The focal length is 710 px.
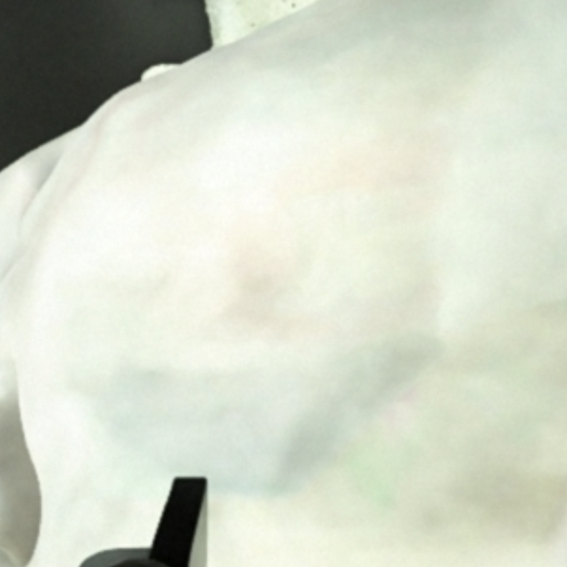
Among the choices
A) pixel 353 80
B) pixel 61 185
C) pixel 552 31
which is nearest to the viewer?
pixel 552 31

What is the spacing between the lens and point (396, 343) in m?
0.17

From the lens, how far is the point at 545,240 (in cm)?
16.0

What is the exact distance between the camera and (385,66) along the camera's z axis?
18.4 cm

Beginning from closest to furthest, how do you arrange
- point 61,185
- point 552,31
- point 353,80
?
point 552,31 < point 353,80 < point 61,185

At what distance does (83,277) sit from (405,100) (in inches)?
4.64

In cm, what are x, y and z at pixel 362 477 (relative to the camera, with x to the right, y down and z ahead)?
(1.9, 4.7, 16.9)

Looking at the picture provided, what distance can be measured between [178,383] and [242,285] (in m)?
0.04

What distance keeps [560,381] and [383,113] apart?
7.7 cm

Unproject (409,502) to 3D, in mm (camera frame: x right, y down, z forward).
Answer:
(30, 52, 166)

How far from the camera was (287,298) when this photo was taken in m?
0.21

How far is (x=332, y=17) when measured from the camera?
22.5 centimetres

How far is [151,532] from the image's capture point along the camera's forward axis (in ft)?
0.61

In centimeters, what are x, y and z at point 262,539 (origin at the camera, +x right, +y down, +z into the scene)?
(-0.5, 6.5, 17.5)

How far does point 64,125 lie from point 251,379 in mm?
337

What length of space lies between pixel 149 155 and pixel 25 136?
0.948 feet

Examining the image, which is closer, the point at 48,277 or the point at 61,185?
the point at 48,277

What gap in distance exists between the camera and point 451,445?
0.16 metres

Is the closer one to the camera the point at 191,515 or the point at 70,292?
the point at 191,515

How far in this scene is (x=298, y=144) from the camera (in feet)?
0.63

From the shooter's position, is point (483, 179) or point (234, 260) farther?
point (234, 260)

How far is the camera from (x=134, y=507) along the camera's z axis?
189 mm

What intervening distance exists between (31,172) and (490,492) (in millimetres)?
232
